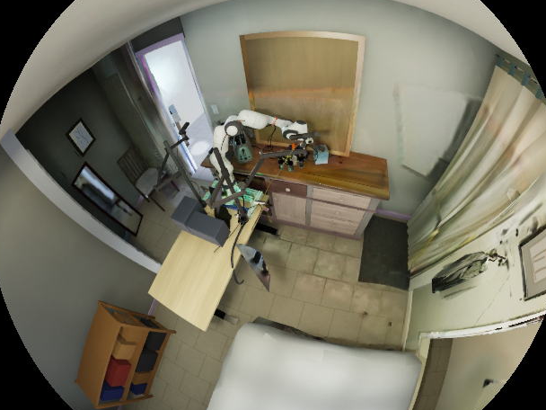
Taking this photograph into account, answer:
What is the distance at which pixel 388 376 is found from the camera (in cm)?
82.1

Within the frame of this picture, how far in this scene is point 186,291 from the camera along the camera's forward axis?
1308 millimetres

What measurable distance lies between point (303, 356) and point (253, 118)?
1.582m

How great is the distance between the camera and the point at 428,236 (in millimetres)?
1548

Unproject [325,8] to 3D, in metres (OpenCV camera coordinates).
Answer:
(0.335, -1.295, 0.823)

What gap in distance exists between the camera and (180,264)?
1440mm

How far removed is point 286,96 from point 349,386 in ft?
7.138

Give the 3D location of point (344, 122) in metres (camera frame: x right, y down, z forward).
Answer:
(0.582, -0.675, 1.467)

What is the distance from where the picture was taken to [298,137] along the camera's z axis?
1.081 meters

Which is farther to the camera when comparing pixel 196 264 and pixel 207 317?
pixel 196 264

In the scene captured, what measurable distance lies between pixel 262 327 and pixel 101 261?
1.475 meters

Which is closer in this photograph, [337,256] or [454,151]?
[454,151]

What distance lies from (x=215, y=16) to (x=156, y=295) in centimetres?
227.0

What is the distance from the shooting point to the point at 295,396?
846 millimetres

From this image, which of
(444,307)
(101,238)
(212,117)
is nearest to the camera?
(444,307)

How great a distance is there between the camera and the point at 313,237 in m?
2.270

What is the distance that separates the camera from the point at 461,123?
1027 millimetres

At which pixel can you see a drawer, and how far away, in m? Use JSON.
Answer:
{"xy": [353, 214], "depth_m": 1.789}
